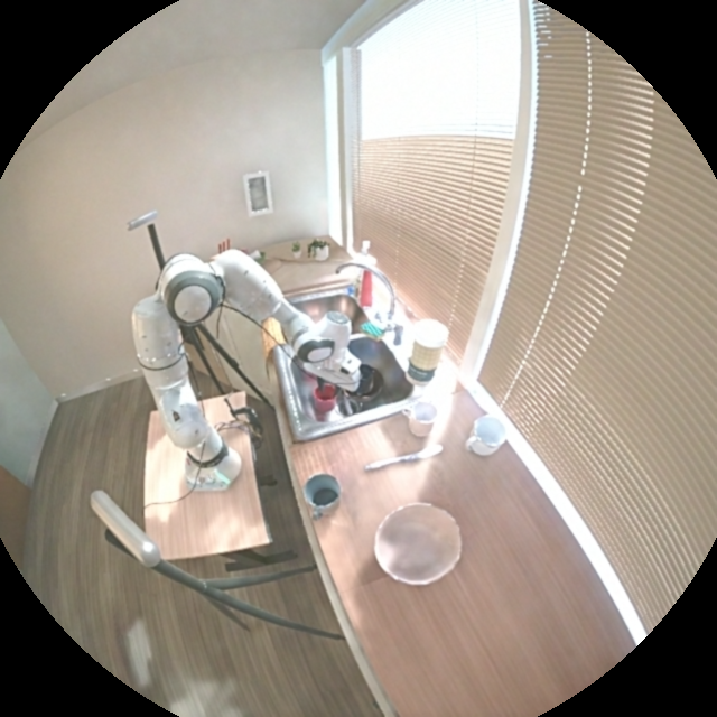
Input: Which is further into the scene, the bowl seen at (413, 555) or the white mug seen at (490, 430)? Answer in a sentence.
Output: It would be the white mug.
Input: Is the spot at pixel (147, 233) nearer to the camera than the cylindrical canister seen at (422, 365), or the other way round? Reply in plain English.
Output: The cylindrical canister seen at (422, 365), by the look of it.
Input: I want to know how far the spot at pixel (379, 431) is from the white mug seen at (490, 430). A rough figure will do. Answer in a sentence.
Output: My estimate is 35 cm.
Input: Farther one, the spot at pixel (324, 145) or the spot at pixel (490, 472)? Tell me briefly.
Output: the spot at pixel (324, 145)
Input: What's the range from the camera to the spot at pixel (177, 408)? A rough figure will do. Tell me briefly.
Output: 54 cm or so.
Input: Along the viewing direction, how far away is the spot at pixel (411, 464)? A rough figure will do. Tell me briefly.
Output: Estimated at 73 cm.
